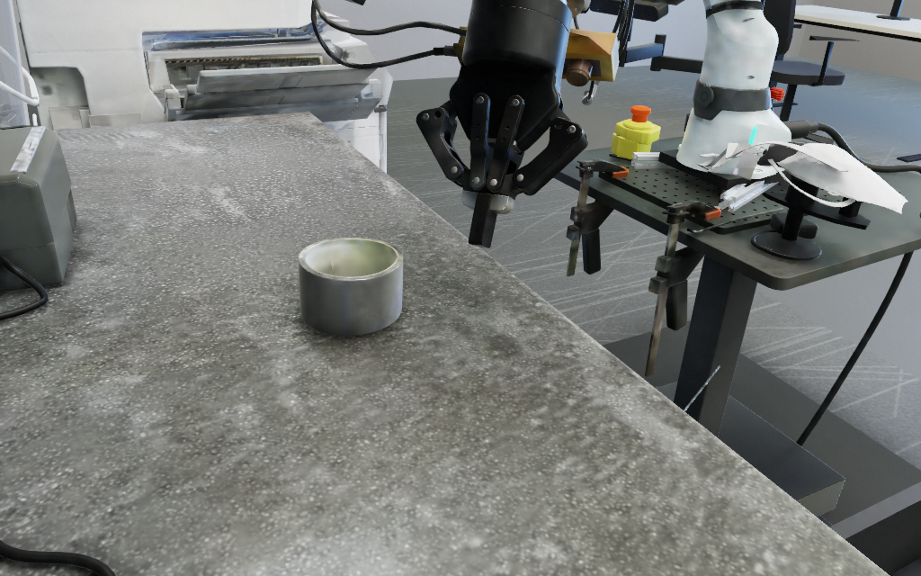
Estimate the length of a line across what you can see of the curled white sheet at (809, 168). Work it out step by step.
Actual size ~ 25.4 cm
Opposite edges: (727, 144), (904, 197)
Apparent size = sqrt((904 - 727)**2 + (197 - 144)**2) = 185 px
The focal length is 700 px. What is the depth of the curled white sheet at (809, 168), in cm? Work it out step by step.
Depth = focal length * actual size / apparent size = 700 * 25.4 / 185 = 96.1 cm
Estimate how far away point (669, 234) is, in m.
1.074
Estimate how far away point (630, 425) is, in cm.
46.1
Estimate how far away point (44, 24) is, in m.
1.210
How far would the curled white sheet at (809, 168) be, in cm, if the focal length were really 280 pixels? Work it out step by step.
Depth = focal length * actual size / apparent size = 280 * 25.4 / 185 = 38.4 cm
